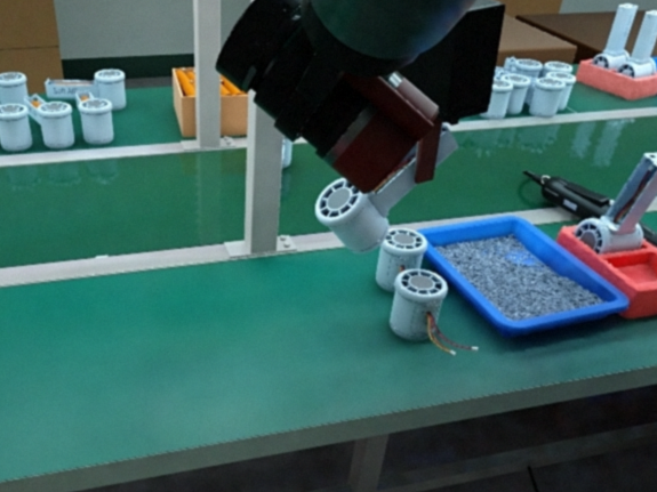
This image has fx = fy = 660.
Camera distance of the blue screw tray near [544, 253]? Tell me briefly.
903 mm or so.
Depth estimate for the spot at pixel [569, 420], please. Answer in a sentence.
I'd say 1727 mm.
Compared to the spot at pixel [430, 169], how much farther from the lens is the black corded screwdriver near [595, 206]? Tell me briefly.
Just about 331 mm.
